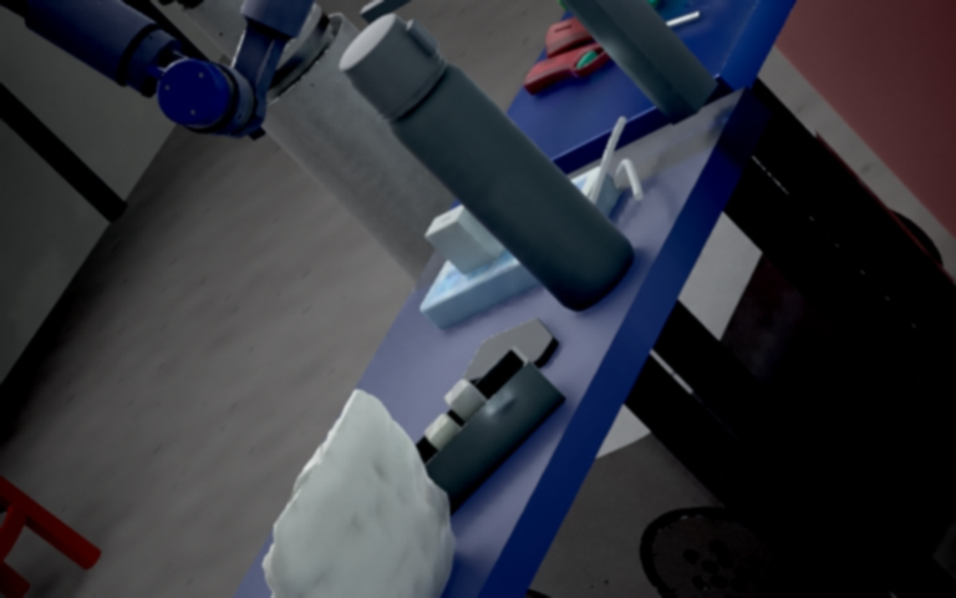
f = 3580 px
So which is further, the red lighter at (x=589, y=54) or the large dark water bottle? red lighter
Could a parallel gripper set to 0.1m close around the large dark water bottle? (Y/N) Y.
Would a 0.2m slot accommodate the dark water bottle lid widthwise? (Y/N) Y.
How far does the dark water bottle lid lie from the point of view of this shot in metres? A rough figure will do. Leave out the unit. 3.1
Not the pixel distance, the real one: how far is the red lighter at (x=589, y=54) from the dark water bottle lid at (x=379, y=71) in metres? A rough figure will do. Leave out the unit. 0.6
